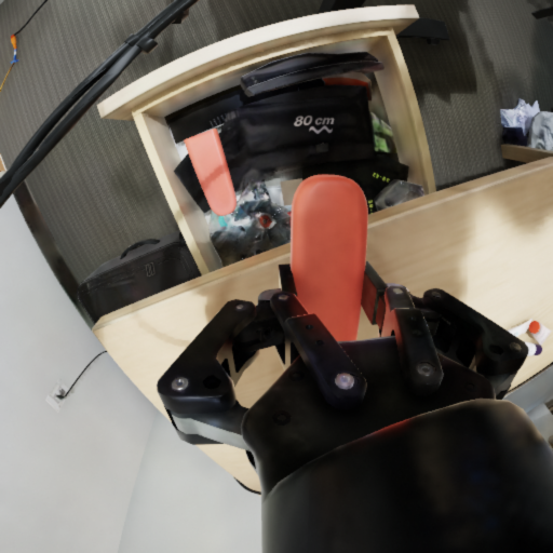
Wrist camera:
[request] how far do my fingers have to go to hit the black folded fabric, each way
(A) right 25 millimetres; up 182 millimetres; forward 183 millimetres
(B) left 25 millimetres; down 182 millimetres; forward 183 millimetres
(C) left 25 millimetres; up 182 millimetres; forward 183 millimetres
(D) right 25 millimetres; down 182 millimetres; forward 183 millimetres
[reply] A
